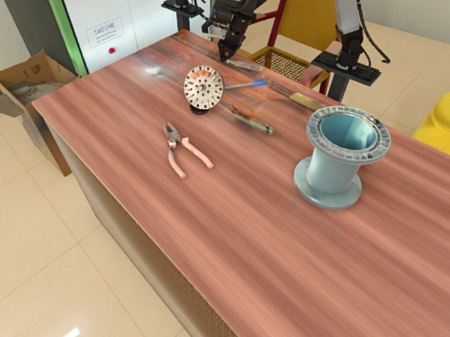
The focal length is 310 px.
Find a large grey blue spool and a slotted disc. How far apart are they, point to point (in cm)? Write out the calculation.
Large grey blue spool: at (317, 184), depth: about 70.1 cm
Slotted disc: at (202, 88), depth: about 91.0 cm
Difference across the image: about 35.4 cm
Depth difference = 91.0 - 70.1 = 20.9 cm
Total distance = sqrt(difference across the image^2 + depth difference^2) = sqrt(35.4^2 + 20.9^2) = 41.1 cm
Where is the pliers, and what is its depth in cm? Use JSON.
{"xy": [171, 145], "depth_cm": 83.5}
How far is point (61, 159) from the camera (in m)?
1.675
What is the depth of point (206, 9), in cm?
190.8
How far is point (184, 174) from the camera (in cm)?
76.7
